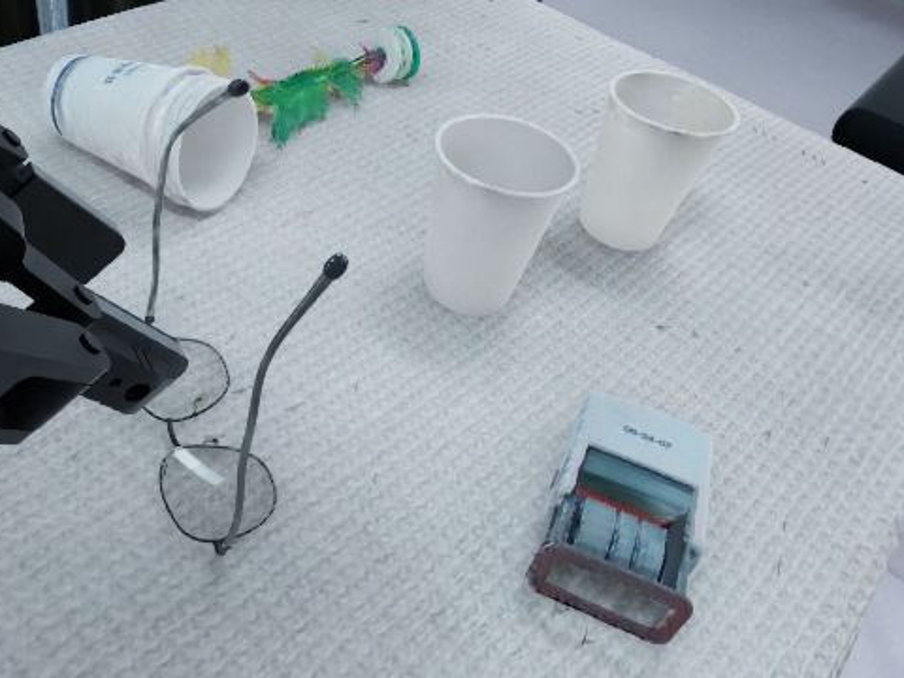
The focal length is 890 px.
breadth of the date stamp - 63 millimetres
camera depth of the date stamp - 396 millimetres
